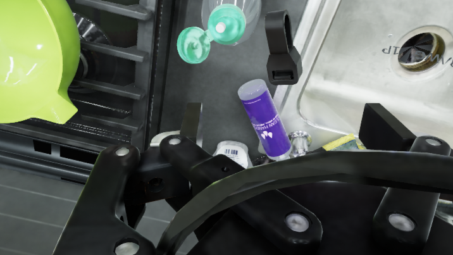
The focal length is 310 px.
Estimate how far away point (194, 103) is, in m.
0.157
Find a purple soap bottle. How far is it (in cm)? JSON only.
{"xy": [260, 104], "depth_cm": 48.7}
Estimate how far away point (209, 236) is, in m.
0.080
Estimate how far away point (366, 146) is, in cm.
15.9
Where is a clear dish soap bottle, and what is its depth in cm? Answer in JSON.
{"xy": [233, 13], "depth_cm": 24.0}
